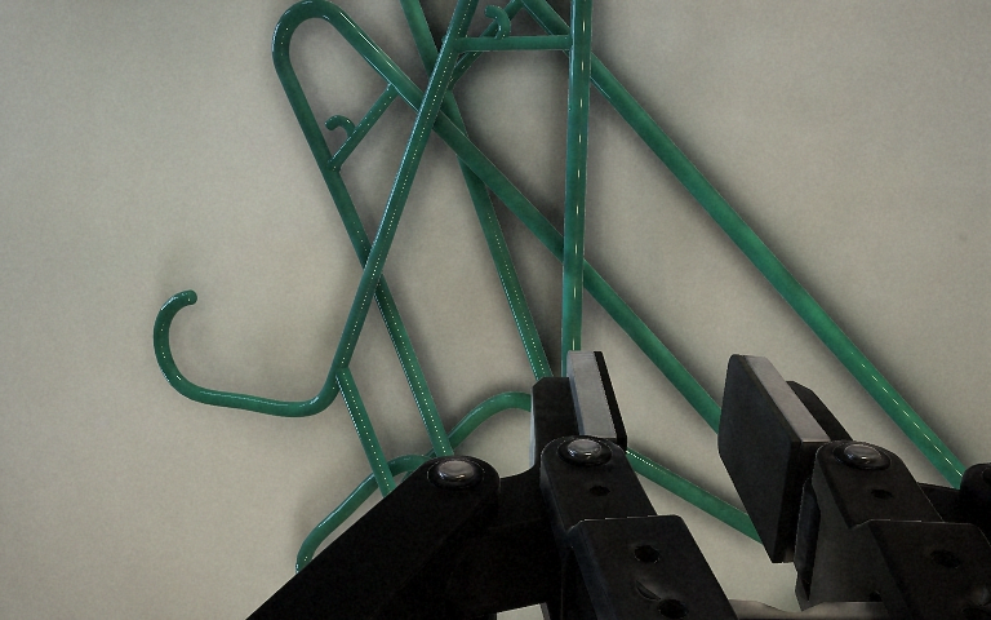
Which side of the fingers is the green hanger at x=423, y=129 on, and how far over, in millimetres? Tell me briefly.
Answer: From here, 61 millimeters left.
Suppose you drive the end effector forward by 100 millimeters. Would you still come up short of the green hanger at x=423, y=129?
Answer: yes
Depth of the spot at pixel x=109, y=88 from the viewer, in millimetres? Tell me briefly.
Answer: Depth: 469 millimeters.
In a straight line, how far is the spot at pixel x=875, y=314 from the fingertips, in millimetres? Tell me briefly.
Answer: approx 216 millimeters
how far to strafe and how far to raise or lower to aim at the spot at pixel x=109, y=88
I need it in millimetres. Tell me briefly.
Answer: Just 239 millimeters left and 25 millimeters up.
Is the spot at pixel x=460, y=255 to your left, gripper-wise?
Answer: yes
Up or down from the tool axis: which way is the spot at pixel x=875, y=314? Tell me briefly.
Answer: It's down.
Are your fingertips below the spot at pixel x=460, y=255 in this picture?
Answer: Yes.
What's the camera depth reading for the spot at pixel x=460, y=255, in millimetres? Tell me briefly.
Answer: Its depth is about 410 millimeters.
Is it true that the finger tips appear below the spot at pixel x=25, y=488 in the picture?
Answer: No.
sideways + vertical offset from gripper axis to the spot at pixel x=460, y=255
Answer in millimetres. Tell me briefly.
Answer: The gripper should go 47 millimeters left and 43 millimeters down.
